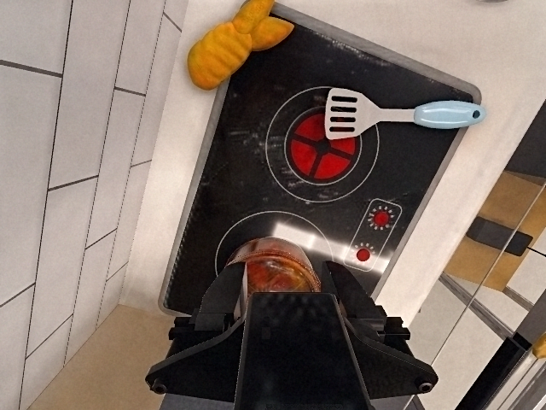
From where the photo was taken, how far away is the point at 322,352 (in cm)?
6.7

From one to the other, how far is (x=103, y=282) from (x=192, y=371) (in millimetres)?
160

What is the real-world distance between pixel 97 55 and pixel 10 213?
7.7 cm

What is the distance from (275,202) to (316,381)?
0.588 ft

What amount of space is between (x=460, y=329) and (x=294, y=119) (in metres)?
1.041

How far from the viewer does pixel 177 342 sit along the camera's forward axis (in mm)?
110

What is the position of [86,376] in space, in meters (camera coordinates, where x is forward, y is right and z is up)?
(0.195, -0.132, -0.122)

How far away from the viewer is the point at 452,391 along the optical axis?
3.246 ft

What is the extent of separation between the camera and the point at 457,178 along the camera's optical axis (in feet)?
0.764

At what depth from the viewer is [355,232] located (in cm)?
24.2

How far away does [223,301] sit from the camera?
119 mm

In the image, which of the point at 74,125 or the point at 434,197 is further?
the point at 434,197

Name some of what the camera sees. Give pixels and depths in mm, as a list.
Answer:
- amber pot (292,250): 223 mm
- orange toy (210,73): 195 mm

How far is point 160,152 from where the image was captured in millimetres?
226

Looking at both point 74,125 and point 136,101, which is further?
point 136,101

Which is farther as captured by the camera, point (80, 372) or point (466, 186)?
point (466, 186)

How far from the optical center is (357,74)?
206 millimetres

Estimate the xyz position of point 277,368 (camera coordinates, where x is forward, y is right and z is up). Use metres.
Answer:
(0.063, 0.001, -0.037)
